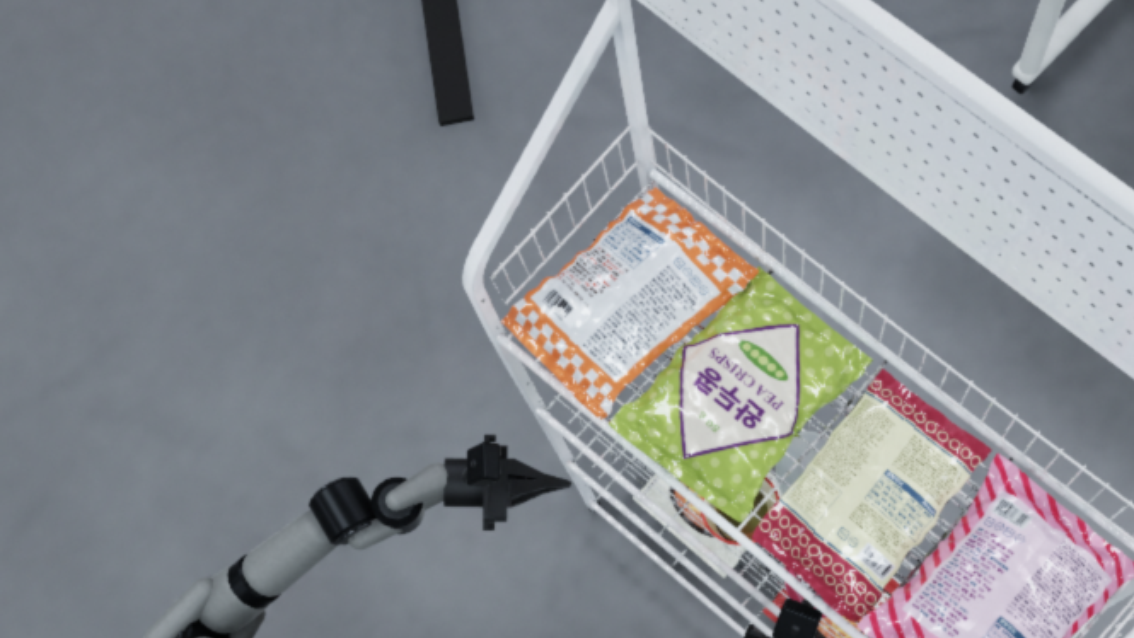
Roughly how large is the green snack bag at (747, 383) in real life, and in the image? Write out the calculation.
Physical span: about 21.8 cm
Edges: (673, 474), (808, 310)
Span in the image = sqrt((808 - 673)^2 + (474 - 310)^2) = 212 px
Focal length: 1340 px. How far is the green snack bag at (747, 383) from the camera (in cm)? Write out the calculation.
Depth = focal length * physical span / span in the image = 1340 * 21.8 / 212 = 137.8 cm
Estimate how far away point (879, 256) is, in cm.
232.3
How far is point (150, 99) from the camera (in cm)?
250.9
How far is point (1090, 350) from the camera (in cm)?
225.7
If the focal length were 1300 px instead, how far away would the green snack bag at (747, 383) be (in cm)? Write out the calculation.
Depth = focal length * physical span / span in the image = 1300 * 21.8 / 212 = 133.7 cm
